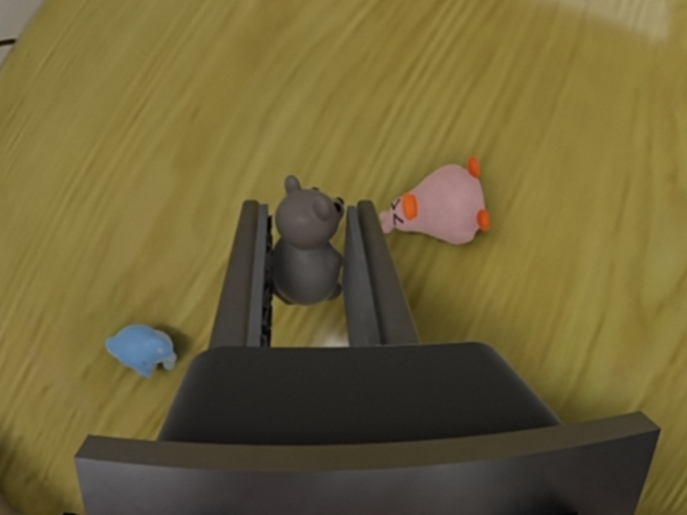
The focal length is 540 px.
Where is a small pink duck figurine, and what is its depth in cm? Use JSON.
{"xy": [445, 210], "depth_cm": 17.2}
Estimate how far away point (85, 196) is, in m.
0.24
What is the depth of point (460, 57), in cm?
21.1
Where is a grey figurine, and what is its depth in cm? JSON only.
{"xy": [306, 285], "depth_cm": 12.6}
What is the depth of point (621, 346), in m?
0.16
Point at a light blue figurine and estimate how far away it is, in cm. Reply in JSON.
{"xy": [131, 348], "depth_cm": 18.1}
